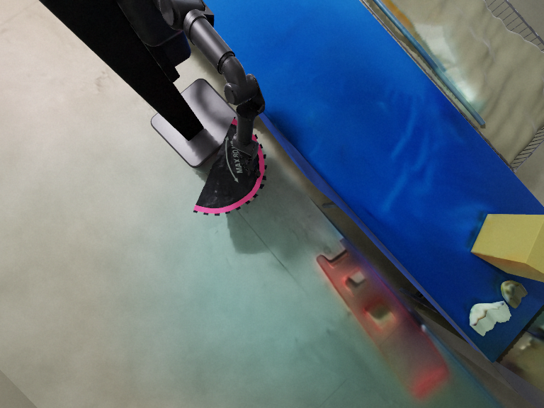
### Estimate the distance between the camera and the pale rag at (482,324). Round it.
4 feet

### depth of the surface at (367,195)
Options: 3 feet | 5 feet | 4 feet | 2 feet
4 feet

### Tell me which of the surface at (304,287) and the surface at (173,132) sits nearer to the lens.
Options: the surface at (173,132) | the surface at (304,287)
the surface at (173,132)

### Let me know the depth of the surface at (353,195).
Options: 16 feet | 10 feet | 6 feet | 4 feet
4 feet

